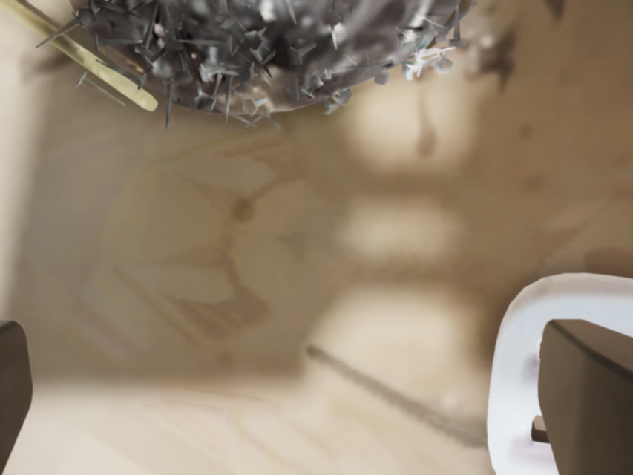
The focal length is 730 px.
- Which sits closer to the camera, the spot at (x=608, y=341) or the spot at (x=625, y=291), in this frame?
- The closer one is the spot at (x=608, y=341).
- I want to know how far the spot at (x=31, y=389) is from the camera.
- Roughly 0.085 metres.
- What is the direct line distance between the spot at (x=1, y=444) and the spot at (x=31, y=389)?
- Around 0.009 metres, point to point.
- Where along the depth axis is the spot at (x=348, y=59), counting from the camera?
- 0.130 metres or so.
